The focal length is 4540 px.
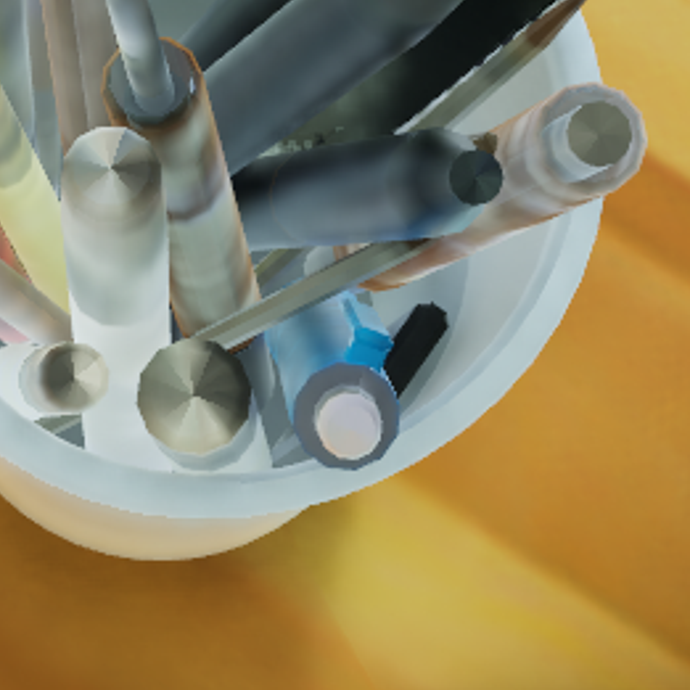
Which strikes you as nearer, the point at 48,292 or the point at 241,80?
the point at 241,80

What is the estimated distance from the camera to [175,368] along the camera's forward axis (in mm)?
404

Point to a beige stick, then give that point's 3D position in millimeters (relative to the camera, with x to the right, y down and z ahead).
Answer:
[46, 323], at (-31, -2, 477)

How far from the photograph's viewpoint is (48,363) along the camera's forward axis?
0.397 m

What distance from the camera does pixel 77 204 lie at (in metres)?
0.393

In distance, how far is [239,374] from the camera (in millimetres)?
405

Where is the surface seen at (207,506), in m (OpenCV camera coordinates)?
(-0.013, 0.015, 0.420)

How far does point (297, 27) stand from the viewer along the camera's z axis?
1.368 ft

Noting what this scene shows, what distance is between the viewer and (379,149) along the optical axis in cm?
41.2

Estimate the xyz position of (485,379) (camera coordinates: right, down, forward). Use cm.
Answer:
(1.3, 0.3, 42.4)

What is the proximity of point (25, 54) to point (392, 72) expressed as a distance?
0.036 m

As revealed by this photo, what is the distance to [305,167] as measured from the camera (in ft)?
1.438

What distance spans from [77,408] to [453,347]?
0.077m

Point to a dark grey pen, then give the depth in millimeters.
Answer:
(281, 56), 423 millimeters

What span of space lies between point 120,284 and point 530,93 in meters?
0.053

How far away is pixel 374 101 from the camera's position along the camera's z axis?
44.5cm

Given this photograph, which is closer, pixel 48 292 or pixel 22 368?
pixel 22 368
